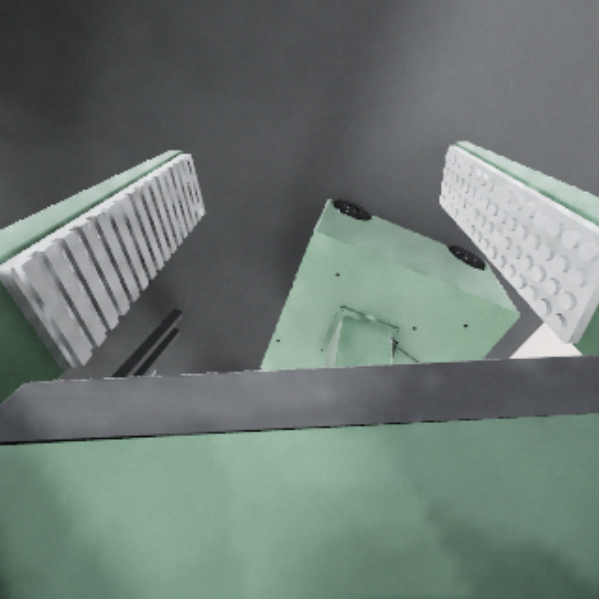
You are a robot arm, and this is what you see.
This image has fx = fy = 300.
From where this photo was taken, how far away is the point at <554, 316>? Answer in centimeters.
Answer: 5.3 centimetres.
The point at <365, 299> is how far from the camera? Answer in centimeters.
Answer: 81.5 centimetres.
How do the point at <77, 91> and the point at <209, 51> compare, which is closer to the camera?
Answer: The point at <209, 51>.
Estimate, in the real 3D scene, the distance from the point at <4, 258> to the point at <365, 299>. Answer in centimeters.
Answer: 79.9 centimetres.
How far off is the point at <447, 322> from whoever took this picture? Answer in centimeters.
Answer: 79.8 centimetres.
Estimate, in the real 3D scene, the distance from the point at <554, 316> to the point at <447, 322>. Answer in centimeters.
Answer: 82.8 centimetres.
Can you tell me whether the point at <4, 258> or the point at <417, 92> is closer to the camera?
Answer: The point at <4, 258>.
